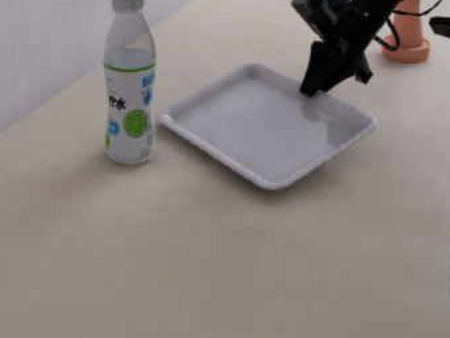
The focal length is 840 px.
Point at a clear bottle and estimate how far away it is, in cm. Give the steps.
Location: (138, 78)
Opposite edges: (105, 84), (153, 84)
Size in pixels = 153 - 105 = 48 px
True size ~ 6.0 cm
Depth = focal length * true size / size in pixels = 840 * 6.0 / 48 = 105.0 cm
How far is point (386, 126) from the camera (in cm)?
118.3
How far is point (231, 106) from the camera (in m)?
1.20
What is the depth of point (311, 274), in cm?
88.4
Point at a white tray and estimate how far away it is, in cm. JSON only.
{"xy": [293, 143], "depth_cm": 109.9}
